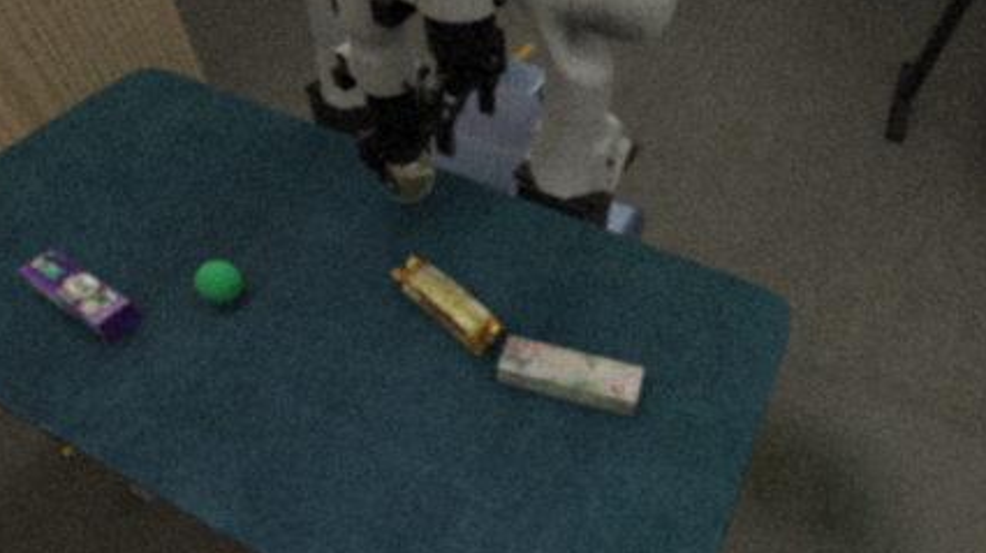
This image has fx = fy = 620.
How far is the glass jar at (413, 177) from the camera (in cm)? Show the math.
True size ≈ 9.0 cm
Opposite edges: (384, 187), (434, 171)
Apparent size = √((434 − 384)² + (187 − 171)²) = 52 px
Depth = focal length × true size / apparent size = 620 × 9.0 / 52 = 107.3 cm
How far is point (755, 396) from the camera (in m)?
0.887
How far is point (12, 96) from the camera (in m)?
1.412
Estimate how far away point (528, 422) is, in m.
0.850
